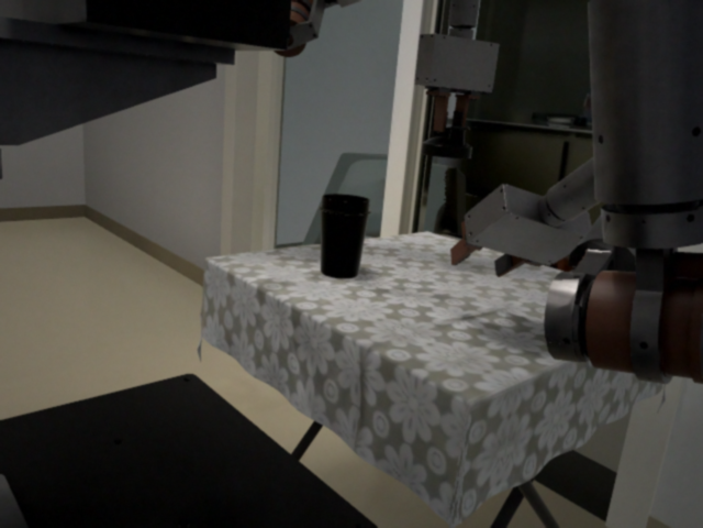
Which one is more in the foreground, the surface at (412, 227) or the black lid at (452, 136)? Reply in plain English.
=> That would be the black lid at (452, 136).
What's the camera depth reading for the black cup at (341, 248)? Reply in plain English.
=> Looks like 99.5 cm.
How much more distant from the viewpoint is the surface at (235, 218) than the surface at (433, 133)? Reply in plain English.
=> Around 129.3 cm, I think.
ok so the surface at (156, 59) and the surface at (160, 497), which one is further away from the camera in this shot
Reply in plain English.
=> The surface at (160, 497) is further.
what is distance of the surface at (304, 26) to the camera
Reply in plain English.
=> Roughly 93.8 cm from the viewpoint.
Say the depth of the surface at (194, 383). Reply in plain English.
=> 97.4 cm from the camera.
how far between the black lid at (452, 136) and the black cup at (341, 248)
Reply in plain English.
=> I'd say 28.1 cm.
